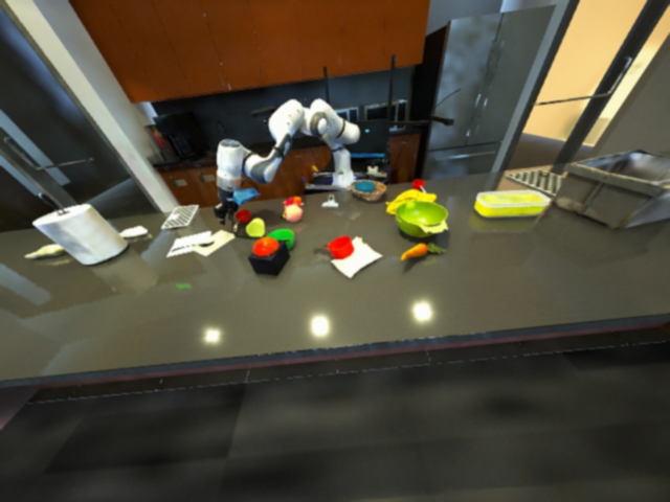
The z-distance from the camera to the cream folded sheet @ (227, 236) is 0.933 m.
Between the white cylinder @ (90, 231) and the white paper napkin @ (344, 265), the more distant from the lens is the white cylinder.
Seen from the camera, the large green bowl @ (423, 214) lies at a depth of 0.841 m.
